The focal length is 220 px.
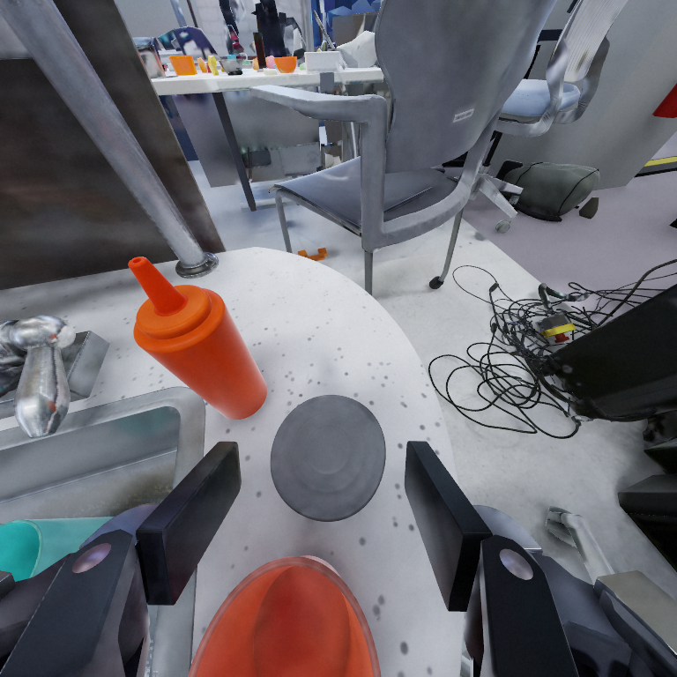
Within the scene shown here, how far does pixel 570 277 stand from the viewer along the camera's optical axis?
106.7 cm

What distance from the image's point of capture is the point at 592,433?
654mm

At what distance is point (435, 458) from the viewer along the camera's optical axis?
7.2 centimetres

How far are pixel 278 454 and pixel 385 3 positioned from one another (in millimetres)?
483

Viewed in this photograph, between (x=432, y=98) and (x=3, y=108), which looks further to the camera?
(x=432, y=98)

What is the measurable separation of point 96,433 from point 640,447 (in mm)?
1183

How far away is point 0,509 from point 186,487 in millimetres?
271

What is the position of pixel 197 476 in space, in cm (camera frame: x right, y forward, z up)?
(-4.3, 6.5, -4.2)

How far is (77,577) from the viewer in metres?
0.04

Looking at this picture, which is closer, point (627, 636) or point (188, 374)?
point (627, 636)

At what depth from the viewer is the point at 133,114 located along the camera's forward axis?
0.535 feet

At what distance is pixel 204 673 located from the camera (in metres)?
0.07

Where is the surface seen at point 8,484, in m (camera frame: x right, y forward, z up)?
(-0.252, 0.165, -0.111)

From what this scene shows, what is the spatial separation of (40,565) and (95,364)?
11.8 centimetres

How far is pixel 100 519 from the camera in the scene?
15.0 centimetres

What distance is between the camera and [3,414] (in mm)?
146

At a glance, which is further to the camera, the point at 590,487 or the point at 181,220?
the point at 590,487

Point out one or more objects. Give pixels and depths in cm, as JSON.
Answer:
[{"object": "orange-red bottle", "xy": [231, 380], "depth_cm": 10.9}, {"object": "gray cylinder cup", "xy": [340, 439], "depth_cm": 8.2}, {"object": "gray chair", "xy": [371, 198], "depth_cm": 44.2}, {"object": "tap lever", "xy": [50, 336], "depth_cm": 13.3}]
